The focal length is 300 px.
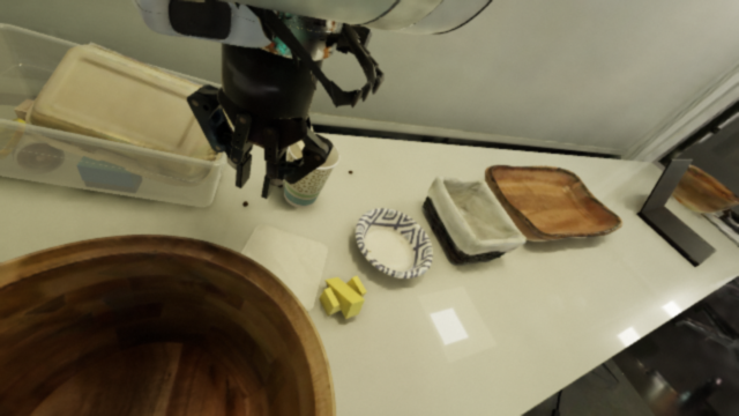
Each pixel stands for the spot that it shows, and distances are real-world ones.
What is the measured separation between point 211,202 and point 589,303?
82.3cm

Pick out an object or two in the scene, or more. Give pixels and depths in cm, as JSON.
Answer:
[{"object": "basket", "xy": [473, 221], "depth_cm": 71.1}, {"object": "yellow block", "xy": [352, 305], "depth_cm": 42.4}, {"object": "stacked yellow blocks", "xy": [328, 305], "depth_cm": 43.4}]

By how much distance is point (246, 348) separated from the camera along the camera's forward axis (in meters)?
0.335

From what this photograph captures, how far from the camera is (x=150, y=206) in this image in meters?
0.452

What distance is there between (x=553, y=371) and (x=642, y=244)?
30.59 inches

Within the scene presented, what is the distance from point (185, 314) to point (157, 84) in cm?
32.2

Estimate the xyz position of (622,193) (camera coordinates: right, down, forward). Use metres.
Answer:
(1.060, -0.060, 1.262)

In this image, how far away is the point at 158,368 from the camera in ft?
1.042

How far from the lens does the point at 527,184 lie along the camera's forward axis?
0.936 metres

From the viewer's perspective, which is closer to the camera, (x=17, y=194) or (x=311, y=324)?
(x=311, y=324)

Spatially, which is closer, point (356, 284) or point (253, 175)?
point (356, 284)

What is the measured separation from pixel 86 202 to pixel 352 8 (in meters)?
0.501

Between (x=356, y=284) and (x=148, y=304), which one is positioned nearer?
(x=148, y=304)

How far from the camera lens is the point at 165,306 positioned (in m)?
0.321

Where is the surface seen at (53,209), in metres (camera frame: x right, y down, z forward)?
(-0.417, 0.002, 0.398)

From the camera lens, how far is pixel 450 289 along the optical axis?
22.28 inches

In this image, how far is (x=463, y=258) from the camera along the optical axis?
1.929 ft

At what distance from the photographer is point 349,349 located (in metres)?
0.424
